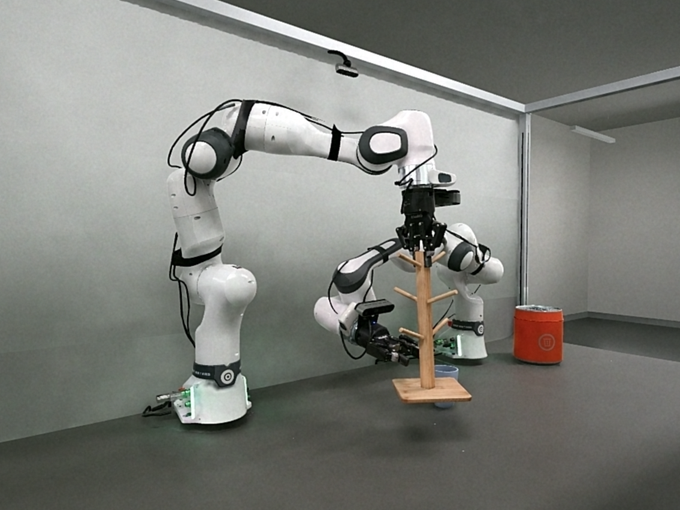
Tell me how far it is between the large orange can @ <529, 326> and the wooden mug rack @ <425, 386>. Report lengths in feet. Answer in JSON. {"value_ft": 2.9}
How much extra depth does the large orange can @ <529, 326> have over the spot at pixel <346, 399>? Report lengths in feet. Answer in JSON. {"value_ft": 1.4}
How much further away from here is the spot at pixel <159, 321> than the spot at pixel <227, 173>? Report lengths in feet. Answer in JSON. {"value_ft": 0.7}
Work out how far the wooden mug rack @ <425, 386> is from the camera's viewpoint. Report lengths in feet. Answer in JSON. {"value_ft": 3.7}
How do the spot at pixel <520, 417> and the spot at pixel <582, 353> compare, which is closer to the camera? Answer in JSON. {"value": "spot at pixel <520, 417>"}
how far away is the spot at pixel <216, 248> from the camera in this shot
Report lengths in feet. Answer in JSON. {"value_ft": 3.9}
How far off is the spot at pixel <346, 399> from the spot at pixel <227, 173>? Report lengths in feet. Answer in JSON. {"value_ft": 2.4}
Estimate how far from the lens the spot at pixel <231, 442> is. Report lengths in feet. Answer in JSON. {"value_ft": 3.6}
